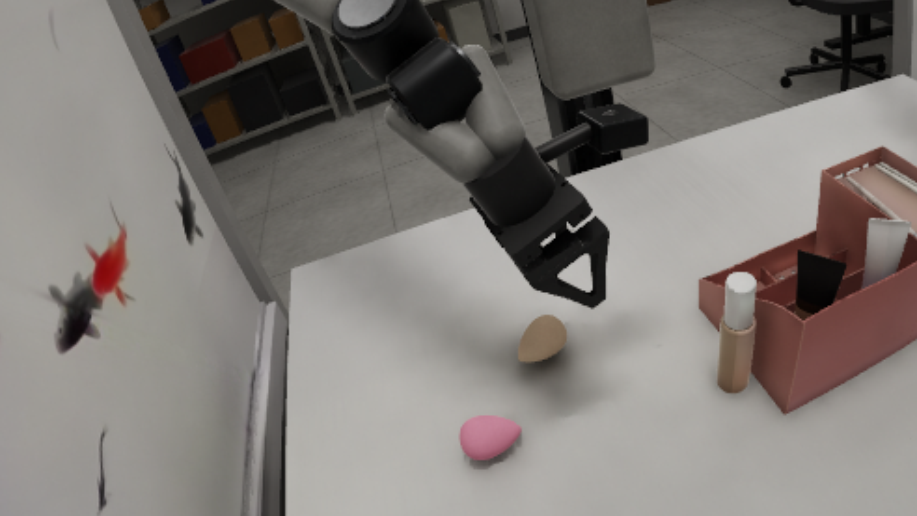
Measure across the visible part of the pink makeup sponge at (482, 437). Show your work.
Actual span ≈ 5.1 cm
Opposite edges: (458, 437), (518, 437)
Span in pixels = 518 − 458 = 60 px
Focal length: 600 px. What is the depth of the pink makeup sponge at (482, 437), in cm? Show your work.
Distance = focal length × actual span / span in pixels = 600 × 5.1 / 60 = 51.0 cm
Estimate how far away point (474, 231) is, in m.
0.804
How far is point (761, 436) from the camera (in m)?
0.434
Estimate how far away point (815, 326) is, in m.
0.386
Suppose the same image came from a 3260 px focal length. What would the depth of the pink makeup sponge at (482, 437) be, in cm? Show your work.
Distance = focal length × actual span / span in pixels = 3260 × 5.1 / 60 = 277.1 cm
